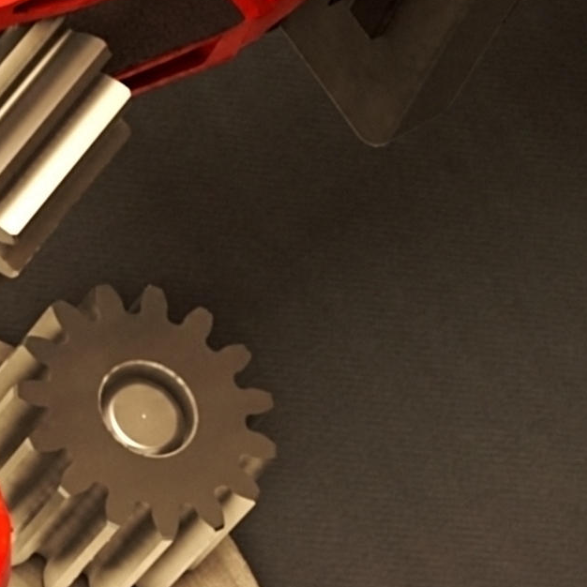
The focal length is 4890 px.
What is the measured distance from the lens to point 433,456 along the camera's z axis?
2.582ft

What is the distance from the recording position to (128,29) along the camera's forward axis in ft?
2.121

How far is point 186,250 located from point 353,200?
1.33 inches

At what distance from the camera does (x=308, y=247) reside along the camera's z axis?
31.34 inches

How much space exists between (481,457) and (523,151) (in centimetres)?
6.0

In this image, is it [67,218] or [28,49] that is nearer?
[28,49]

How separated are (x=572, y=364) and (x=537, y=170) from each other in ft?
0.119

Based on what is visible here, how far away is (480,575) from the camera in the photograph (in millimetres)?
780

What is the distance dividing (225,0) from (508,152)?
17.7 centimetres

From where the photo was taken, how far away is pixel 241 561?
75.3 centimetres

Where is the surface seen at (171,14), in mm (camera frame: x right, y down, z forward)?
(-16, -37, 649)

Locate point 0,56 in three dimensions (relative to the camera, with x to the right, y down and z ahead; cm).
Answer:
(-3.6, -2.9, 59.2)

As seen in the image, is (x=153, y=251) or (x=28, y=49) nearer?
(x=28, y=49)

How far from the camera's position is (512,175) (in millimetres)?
820

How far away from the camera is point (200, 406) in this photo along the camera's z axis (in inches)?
28.77

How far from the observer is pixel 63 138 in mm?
601
